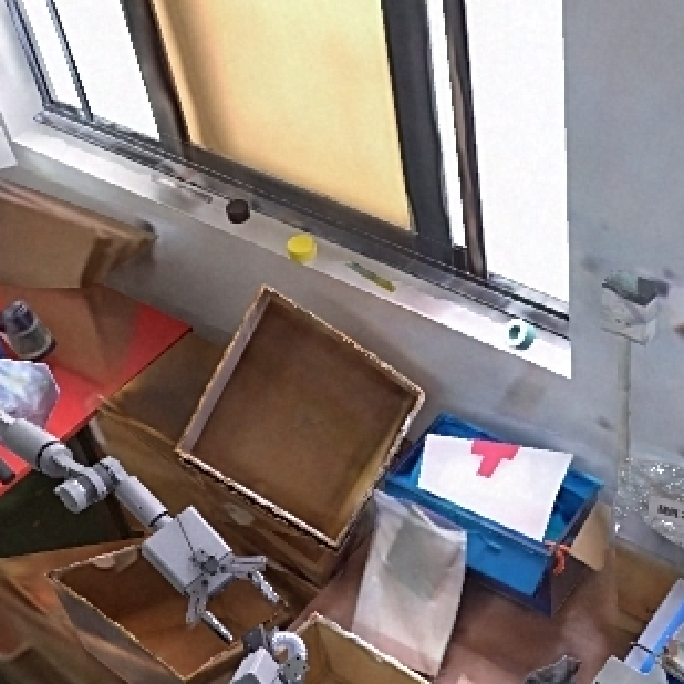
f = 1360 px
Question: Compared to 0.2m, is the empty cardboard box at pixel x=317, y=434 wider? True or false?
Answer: true

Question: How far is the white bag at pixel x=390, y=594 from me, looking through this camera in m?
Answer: approx. 2.37m

